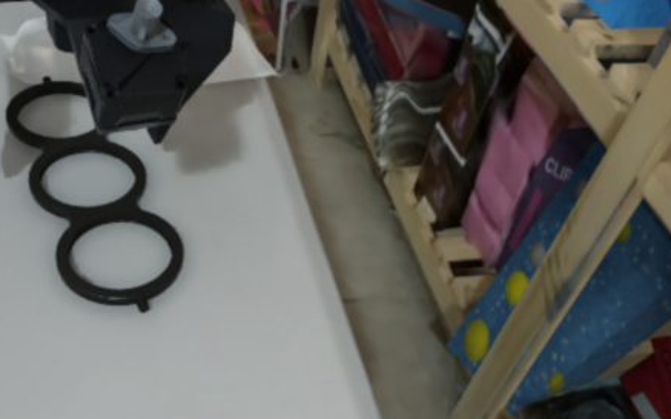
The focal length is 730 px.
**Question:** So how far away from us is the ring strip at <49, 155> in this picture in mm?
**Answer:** 353 mm

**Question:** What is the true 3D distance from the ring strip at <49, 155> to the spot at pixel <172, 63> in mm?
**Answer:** 170 mm

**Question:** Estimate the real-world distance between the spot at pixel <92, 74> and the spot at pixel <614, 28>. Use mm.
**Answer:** 696 mm

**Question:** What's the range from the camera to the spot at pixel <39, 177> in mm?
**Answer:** 341 mm

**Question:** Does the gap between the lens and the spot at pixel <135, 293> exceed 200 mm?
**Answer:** yep

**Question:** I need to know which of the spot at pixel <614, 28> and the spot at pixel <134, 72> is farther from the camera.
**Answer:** the spot at pixel <614, 28>

